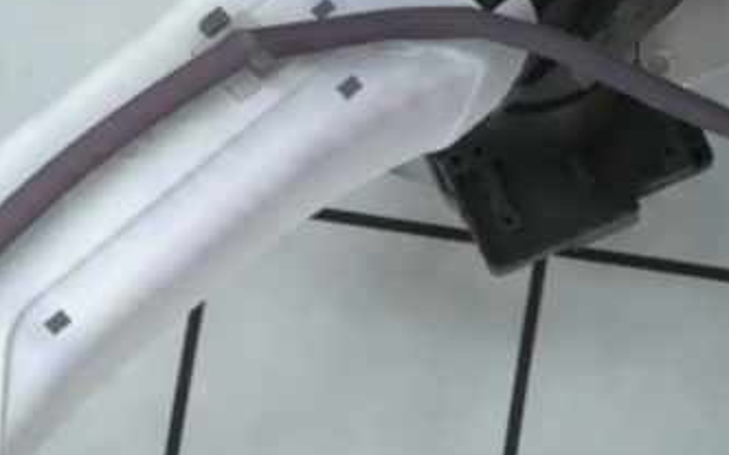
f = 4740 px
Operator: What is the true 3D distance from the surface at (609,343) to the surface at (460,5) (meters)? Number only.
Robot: 0.4
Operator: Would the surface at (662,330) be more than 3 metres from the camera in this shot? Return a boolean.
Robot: false
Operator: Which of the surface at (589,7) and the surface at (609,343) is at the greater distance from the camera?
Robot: surface at (609,343)
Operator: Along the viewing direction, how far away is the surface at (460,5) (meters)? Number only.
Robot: 1.0
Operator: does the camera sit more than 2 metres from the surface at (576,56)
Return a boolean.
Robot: false
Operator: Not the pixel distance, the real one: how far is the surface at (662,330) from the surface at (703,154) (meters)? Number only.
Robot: 0.2
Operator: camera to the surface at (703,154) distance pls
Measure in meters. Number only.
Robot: 1.2
